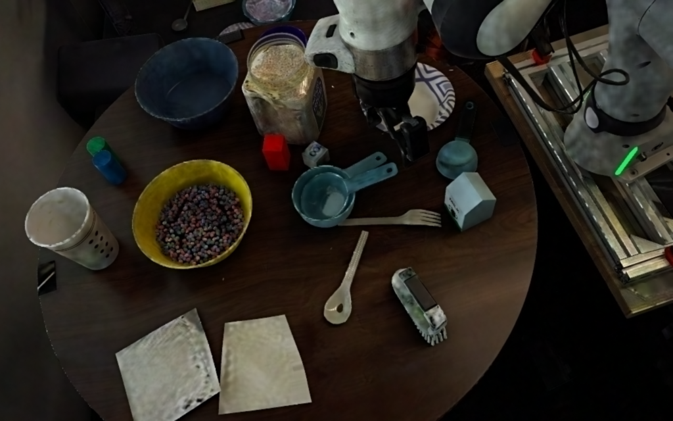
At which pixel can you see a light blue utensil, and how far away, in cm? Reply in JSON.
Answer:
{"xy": [461, 158], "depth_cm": 84.5}

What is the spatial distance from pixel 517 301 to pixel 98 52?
5.466 feet

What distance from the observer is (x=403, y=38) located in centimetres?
61.2

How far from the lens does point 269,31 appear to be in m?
1.037

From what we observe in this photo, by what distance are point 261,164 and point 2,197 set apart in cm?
92.6

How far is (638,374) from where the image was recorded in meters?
1.724

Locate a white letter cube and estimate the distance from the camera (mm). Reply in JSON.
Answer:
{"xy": [316, 157], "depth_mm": 877}

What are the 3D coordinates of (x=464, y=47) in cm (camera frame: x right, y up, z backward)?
(12.1, 15.4, -53.9)

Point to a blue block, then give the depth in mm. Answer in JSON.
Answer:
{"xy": [105, 158], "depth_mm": 887}

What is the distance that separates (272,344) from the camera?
0.782 m

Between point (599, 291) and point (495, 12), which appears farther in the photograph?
point (599, 291)

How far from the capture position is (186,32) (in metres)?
2.008

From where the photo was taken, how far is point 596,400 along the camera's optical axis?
170.2cm

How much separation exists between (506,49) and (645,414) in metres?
1.544

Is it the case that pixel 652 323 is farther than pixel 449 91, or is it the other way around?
pixel 652 323

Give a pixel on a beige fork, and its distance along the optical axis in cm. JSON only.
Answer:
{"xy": [413, 214], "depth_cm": 83.5}

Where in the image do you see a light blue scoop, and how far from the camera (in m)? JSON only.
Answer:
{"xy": [365, 163], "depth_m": 0.847}

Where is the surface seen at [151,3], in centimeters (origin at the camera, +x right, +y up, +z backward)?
(-67.9, 75.8, -209.5)

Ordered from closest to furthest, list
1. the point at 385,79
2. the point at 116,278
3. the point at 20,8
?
the point at 385,79 < the point at 116,278 < the point at 20,8

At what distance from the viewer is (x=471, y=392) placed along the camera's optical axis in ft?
5.737

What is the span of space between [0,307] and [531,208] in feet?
4.090

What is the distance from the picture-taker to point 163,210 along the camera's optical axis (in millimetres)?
866

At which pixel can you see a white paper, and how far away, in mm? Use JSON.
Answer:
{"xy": [175, 371], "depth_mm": 778}
